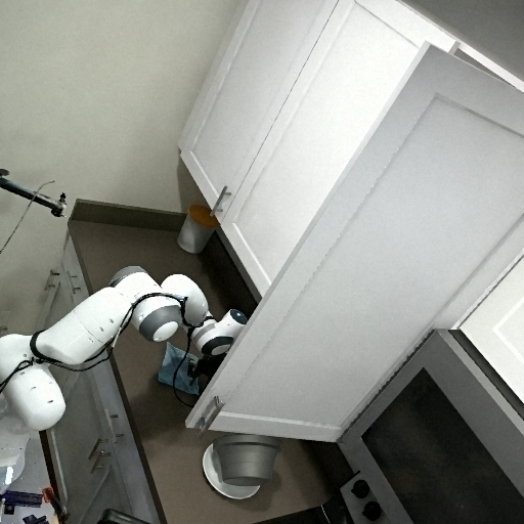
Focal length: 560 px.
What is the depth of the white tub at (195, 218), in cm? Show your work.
Real span ≈ 22.4 cm
Edges: (187, 250), (208, 207)
Span in pixels = √((208 − 187)² + (250 − 207)²) = 48 px
Distance from the camera = focal length × real span / span in pixels = 560 × 22.4 / 48 = 261.3 cm
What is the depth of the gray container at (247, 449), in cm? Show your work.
Real span ≈ 16.9 cm
Edges: (219, 460), (275, 460)
Span in pixels = 275 − 219 = 56 px
Distance from the camera = focal length × real span / span in pixels = 560 × 16.9 / 56 = 169.0 cm
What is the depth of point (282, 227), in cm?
174.7
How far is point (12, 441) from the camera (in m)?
1.357
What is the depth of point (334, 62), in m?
1.616
